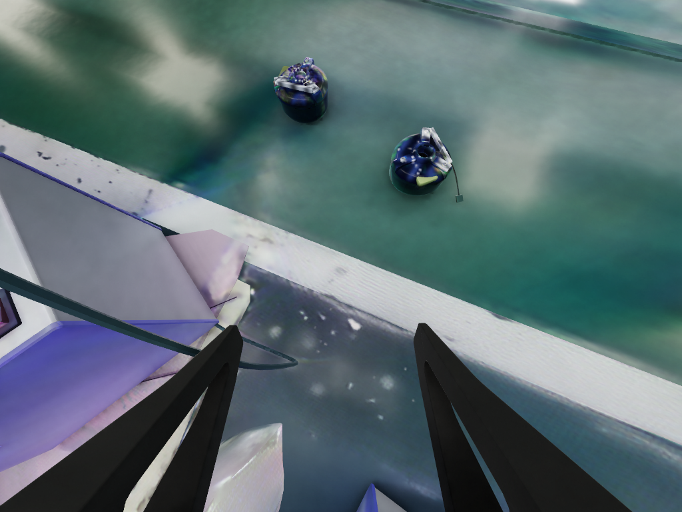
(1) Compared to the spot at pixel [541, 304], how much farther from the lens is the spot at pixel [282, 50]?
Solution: ~10.1cm
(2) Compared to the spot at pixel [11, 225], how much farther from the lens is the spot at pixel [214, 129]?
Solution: ~19.3cm
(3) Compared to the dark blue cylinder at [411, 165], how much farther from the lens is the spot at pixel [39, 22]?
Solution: ~13.5cm
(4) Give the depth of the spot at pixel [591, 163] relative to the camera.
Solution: ~28.6cm
